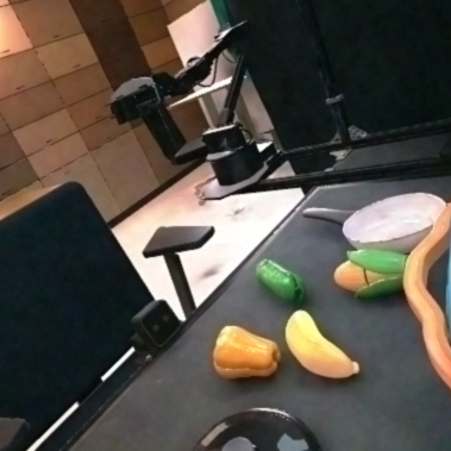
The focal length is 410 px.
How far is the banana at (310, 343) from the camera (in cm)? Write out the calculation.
True size ≈ 7.0 cm
Edges: (288, 321), (342, 377)
Size in pixels = √((342 − 288)² + (377 − 321)²) = 78 px
Distance = focal length × true size ÷ size in pixels = 410 × 7.0 ÷ 78 = 36.8 cm
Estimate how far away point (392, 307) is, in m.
0.403
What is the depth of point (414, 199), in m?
0.517
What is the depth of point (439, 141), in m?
0.710
